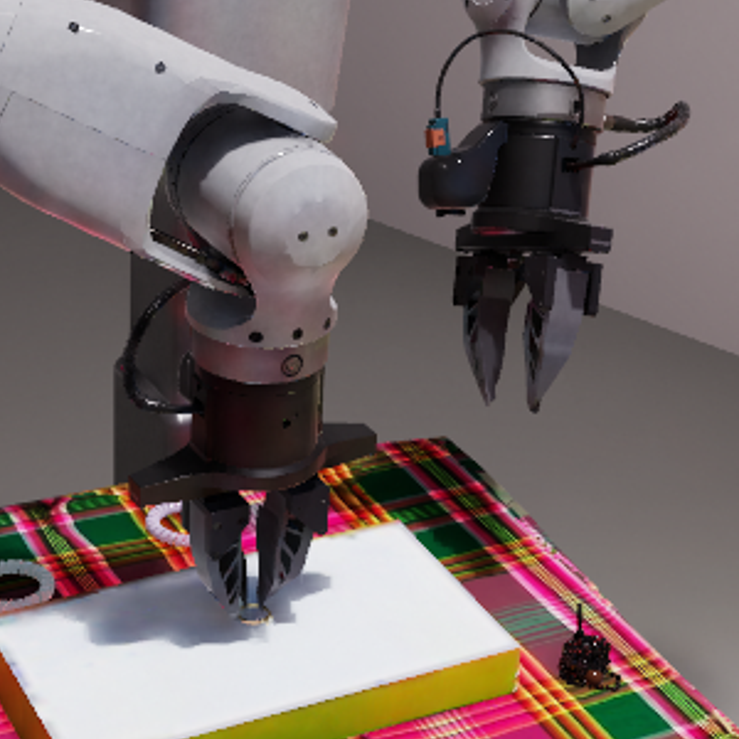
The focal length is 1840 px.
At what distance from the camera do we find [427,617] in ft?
3.644

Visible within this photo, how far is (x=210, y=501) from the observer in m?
1.022

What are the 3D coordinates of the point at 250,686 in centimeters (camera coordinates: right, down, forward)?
(-6.8, 17.9, 103.9)

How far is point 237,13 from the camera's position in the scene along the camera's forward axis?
1212 millimetres

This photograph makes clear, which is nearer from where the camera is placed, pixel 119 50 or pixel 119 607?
pixel 119 50

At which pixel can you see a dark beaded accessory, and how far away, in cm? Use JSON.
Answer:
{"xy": [582, 656], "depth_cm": 111.8}

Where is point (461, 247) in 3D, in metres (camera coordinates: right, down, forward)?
(0.060, -0.079, 1.197)

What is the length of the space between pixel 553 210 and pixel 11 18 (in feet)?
1.213

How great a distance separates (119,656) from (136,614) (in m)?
0.043

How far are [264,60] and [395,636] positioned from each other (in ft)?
1.332

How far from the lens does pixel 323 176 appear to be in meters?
0.916

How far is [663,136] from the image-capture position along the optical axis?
1093 mm

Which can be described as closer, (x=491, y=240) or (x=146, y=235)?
(x=146, y=235)

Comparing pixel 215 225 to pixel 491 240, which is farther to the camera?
pixel 491 240

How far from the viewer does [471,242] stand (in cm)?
118.1

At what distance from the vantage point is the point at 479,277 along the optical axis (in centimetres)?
116.3

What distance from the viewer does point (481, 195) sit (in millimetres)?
1109

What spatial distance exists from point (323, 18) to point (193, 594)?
406 mm
